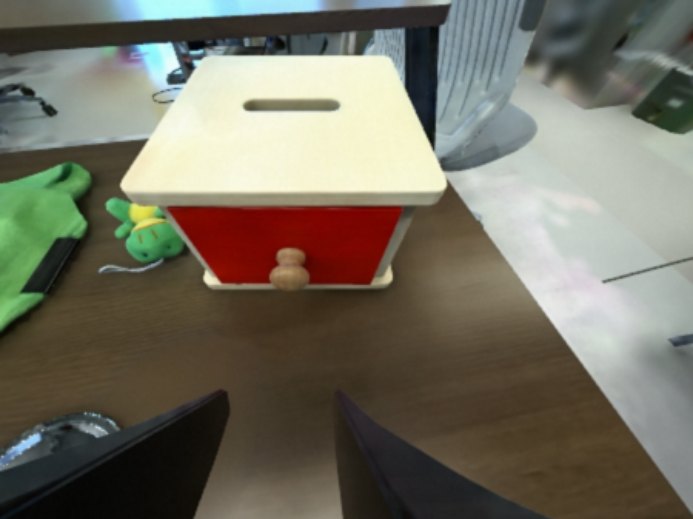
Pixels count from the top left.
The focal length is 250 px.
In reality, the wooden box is 14.7 cm wide.
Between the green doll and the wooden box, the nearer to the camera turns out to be the wooden box.
